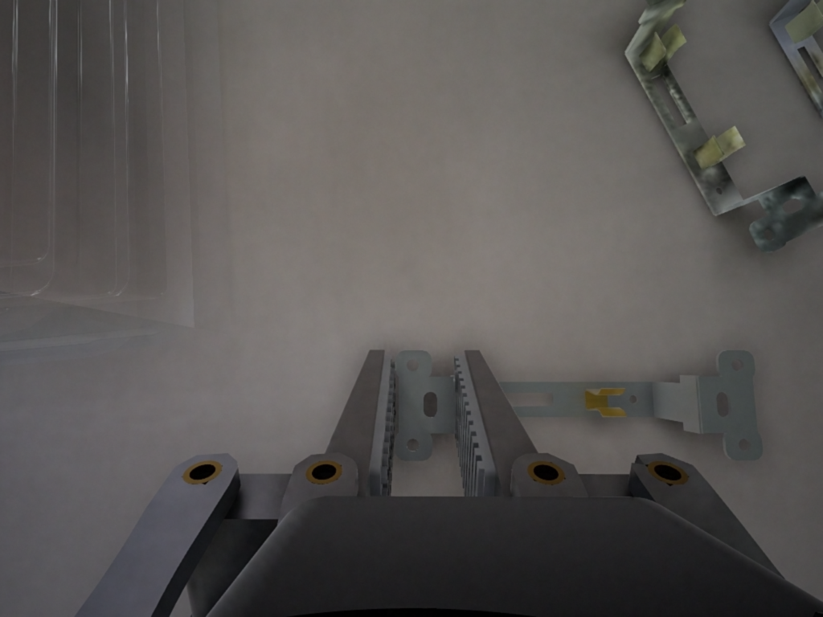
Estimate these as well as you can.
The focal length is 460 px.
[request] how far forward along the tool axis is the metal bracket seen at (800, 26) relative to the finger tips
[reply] 64 mm.
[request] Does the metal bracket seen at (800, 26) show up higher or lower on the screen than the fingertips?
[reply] Higher.
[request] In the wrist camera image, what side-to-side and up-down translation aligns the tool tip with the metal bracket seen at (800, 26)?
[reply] 134 mm right; 110 mm up.
